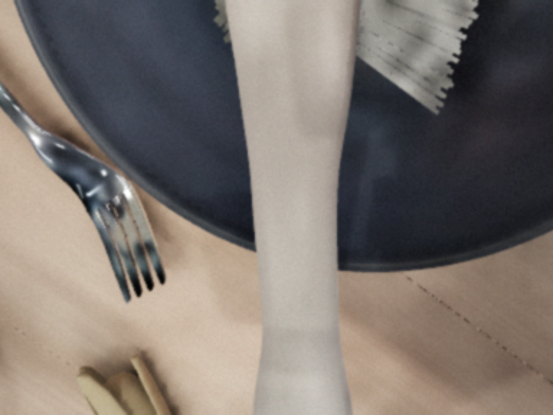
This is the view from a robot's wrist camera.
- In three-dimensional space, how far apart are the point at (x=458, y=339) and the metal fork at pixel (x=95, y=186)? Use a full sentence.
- Between the point at (x=458, y=339) and the metal fork at pixel (x=95, y=186), the distance is 147 millimetres.
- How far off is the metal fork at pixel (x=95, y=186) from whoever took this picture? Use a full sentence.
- The photo places the metal fork at pixel (x=95, y=186) at a depth of 232 millimetres.
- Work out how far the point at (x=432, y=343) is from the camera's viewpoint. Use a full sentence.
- The point at (x=432, y=343) is at a depth of 234 millimetres.
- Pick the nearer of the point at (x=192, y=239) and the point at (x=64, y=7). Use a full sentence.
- Of the point at (x=192, y=239) and the point at (x=64, y=7), the camera is closer to the point at (x=64, y=7).
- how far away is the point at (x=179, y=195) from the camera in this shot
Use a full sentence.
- The range from the camera to the point at (x=179, y=195) is 149 millimetres.
